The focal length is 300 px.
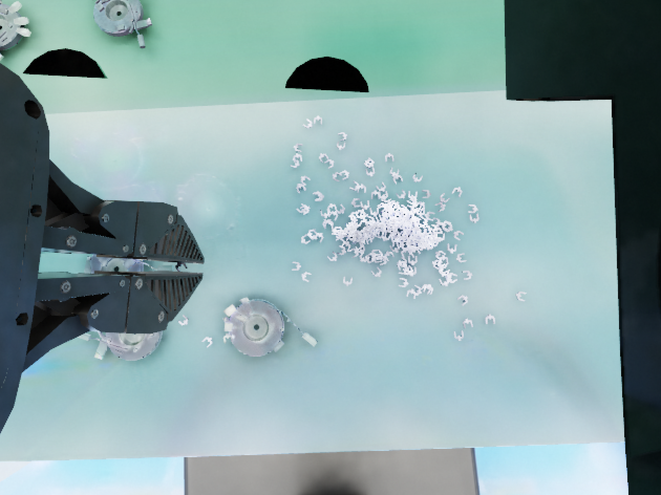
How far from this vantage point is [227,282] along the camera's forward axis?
0.766 ft

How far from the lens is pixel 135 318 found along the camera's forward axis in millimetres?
126

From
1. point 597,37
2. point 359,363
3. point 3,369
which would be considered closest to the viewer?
point 597,37

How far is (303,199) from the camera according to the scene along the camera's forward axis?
0.24 meters

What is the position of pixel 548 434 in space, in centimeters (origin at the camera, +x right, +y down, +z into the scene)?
(15.6, 13.7, 23.7)

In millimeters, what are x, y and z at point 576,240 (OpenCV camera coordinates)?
(189, -5, 254)

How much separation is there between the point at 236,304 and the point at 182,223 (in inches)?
3.56

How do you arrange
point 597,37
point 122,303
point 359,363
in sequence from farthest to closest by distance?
point 359,363, point 122,303, point 597,37

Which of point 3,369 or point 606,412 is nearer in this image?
point 3,369

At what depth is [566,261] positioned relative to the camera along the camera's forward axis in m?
0.25

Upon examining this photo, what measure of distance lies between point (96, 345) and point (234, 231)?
0.14 meters

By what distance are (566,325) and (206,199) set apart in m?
0.30

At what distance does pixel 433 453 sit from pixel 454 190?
57.6 cm

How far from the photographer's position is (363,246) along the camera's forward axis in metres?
0.24

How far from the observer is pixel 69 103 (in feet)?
0.80

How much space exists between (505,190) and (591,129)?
0.290 feet

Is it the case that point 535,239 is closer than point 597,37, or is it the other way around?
point 597,37

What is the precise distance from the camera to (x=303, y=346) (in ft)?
0.76

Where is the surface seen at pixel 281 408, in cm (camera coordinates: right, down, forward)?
(-3.9, 12.1, 22.6)

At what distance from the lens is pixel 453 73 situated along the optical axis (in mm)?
266

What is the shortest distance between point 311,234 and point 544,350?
0.644 feet

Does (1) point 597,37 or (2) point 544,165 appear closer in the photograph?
(1) point 597,37

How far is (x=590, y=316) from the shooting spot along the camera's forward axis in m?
0.25
